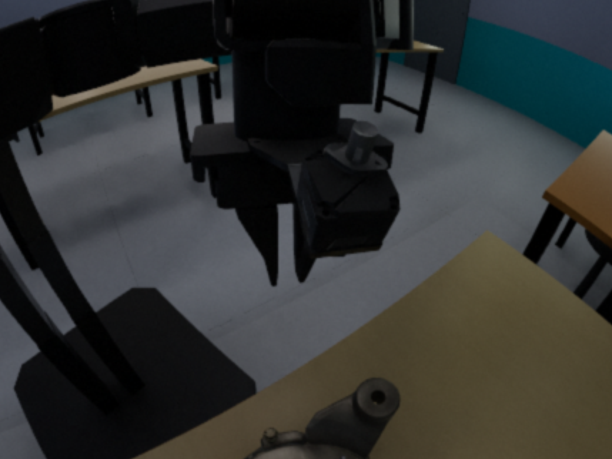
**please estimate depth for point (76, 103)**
roughly 44.6 inches

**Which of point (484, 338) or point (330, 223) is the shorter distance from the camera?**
point (330, 223)

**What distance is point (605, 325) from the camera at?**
roughly 16.3 inches

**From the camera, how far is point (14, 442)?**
roughly 29.6 inches

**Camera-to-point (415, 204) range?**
roughly 76.2 inches

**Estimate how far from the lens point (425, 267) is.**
roughly 61.0 inches

